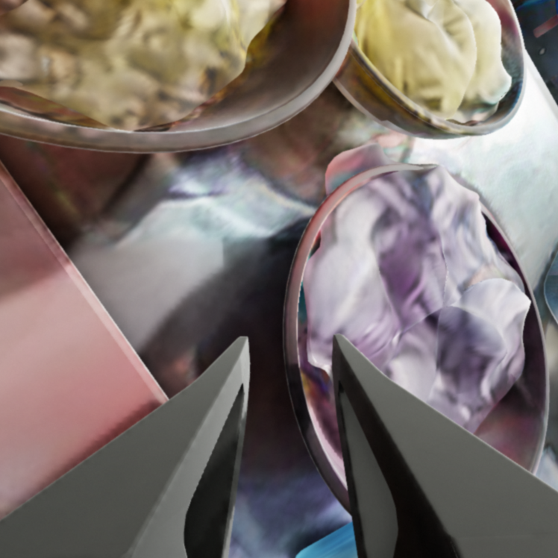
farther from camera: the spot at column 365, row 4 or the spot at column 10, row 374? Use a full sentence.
For the spot at column 365, row 4 versus the spot at column 10, row 374, the deeper object is the spot at column 365, row 4.
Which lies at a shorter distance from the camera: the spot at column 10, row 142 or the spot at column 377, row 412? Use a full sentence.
Comparing the spot at column 10, row 142 with the spot at column 377, row 412, the nearer to the camera is the spot at column 377, row 412.
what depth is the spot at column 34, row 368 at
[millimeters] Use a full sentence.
The distance between the lens and the spot at column 34, row 368 is 109 mm.
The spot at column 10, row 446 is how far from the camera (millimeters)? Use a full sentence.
The camera is separated from the spot at column 10, row 446 by 106 mm.
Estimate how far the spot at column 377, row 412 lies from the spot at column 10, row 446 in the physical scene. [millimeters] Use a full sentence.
The spot at column 10, row 446 and the spot at column 377, row 412 sit about 104 mm from each other.
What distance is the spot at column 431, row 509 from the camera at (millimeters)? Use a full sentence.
The spot at column 431, row 509 appears at a camera distance of 43 mm.
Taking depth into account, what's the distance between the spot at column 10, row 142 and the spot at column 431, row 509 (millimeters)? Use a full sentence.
The spot at column 10, row 142 and the spot at column 431, row 509 are 169 mm apart.
